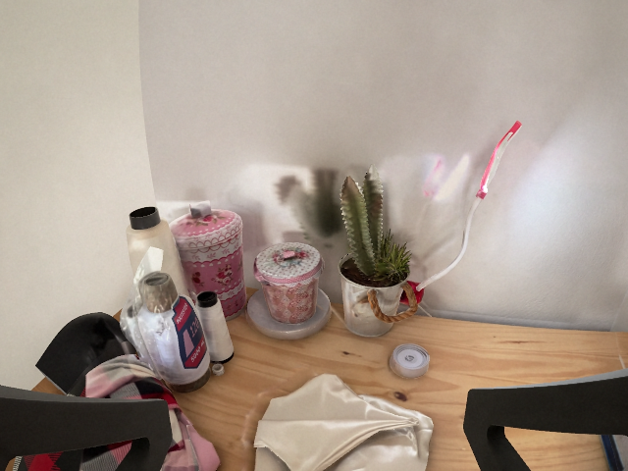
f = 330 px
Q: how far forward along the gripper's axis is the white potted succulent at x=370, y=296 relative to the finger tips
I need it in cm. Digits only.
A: 37.8
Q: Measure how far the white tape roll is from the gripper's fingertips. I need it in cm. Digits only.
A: 42.7
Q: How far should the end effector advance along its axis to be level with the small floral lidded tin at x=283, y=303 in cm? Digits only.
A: 43.4
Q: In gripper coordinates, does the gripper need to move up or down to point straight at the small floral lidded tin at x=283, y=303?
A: down
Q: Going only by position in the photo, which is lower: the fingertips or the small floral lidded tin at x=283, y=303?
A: the fingertips
